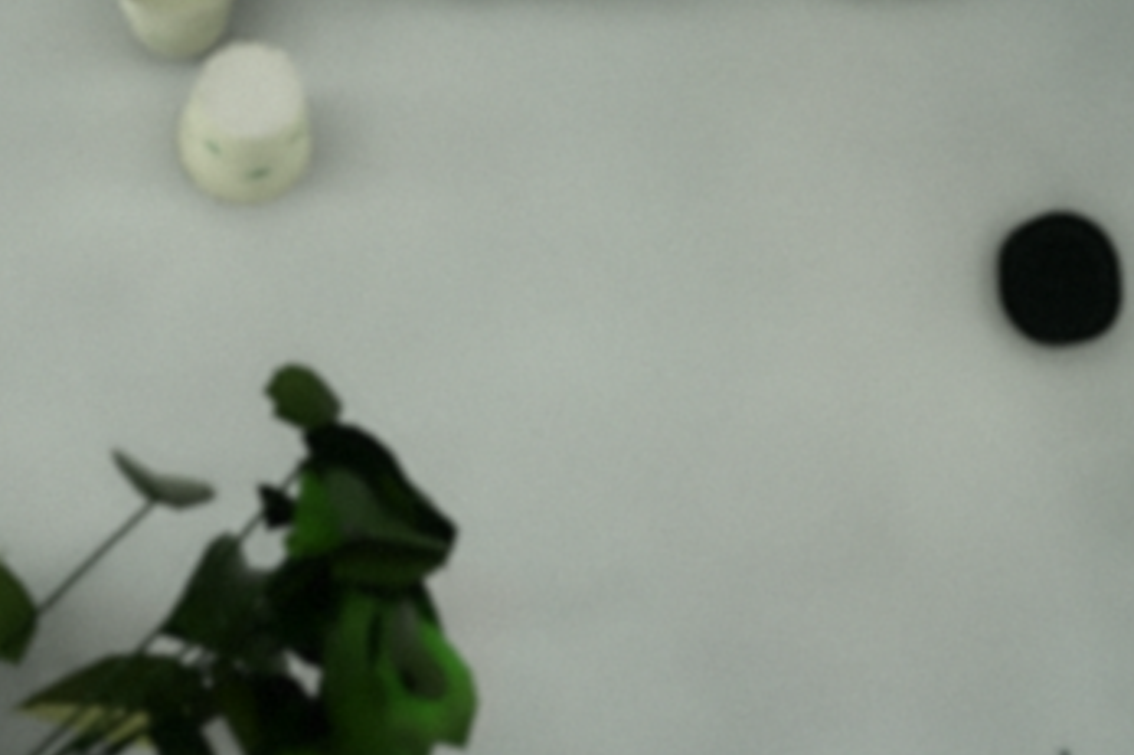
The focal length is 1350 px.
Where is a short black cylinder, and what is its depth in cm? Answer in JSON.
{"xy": [1073, 285], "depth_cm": 81.3}
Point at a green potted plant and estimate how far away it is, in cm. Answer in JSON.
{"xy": [380, 632], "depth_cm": 50.5}
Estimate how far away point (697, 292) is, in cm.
79.4
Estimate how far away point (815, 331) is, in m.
0.803
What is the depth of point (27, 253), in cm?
72.2
